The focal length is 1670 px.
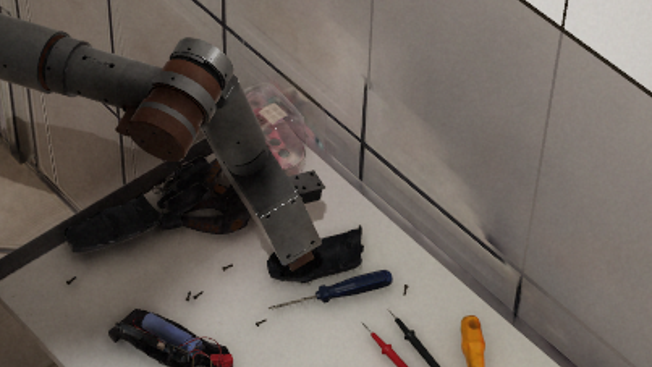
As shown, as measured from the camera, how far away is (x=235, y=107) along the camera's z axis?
1501 millimetres

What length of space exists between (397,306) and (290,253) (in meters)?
0.191

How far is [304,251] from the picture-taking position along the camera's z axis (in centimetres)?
160.2

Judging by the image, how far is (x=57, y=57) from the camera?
147.8 cm

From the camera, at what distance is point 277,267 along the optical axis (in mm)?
1761

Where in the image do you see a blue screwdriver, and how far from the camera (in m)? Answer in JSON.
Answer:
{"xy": [371, 285], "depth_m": 1.738}

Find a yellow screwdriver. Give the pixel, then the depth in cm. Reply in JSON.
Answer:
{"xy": [476, 359], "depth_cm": 166.9}

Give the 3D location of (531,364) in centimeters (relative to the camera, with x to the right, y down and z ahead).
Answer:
(20.9, 18.4, 169.2)

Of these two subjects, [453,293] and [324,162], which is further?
[324,162]

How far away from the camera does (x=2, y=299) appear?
173.8cm

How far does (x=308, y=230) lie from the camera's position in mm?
1584

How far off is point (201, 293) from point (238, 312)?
0.151ft

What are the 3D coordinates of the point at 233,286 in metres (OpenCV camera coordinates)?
(-0.097, 0.109, 1.753)

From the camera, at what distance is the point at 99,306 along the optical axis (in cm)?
173.4

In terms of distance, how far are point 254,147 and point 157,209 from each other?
30.5cm

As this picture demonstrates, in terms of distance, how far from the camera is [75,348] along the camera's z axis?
1.698m

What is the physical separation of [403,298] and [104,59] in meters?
0.452

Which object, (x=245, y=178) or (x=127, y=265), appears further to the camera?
(x=127, y=265)

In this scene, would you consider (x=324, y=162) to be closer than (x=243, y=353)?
No
